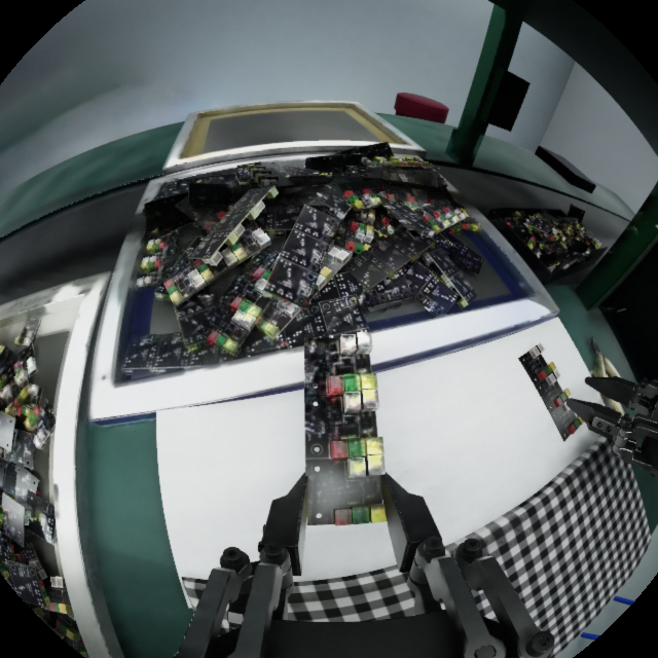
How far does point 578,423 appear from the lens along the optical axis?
205 mm

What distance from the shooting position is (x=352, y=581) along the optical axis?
0.134 meters

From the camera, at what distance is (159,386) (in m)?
0.193

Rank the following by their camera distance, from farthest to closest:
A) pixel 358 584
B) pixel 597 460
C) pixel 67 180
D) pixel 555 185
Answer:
pixel 555 185 → pixel 67 180 → pixel 597 460 → pixel 358 584

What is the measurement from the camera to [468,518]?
0.166 m

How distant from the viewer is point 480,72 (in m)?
0.348

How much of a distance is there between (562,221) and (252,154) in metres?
0.623

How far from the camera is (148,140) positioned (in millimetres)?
509

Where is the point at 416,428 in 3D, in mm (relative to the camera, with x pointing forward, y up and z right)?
(205, -78, 69)

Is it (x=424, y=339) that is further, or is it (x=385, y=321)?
(x=385, y=321)

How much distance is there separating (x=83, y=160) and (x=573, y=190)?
5.291ft

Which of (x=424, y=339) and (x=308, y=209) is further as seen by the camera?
(x=308, y=209)

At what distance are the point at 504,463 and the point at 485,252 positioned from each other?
284 millimetres

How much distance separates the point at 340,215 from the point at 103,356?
27.1 cm

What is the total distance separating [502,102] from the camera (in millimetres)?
369

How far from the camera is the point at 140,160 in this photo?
0.437m

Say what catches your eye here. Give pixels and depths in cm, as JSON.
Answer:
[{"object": "shallow rectangular tray", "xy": [295, 135], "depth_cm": 50.7}, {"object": "circuit board strip", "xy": [334, 495], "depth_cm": 12.4}]

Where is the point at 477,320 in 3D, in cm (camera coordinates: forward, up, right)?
(25.5, 0.9, 14.8)
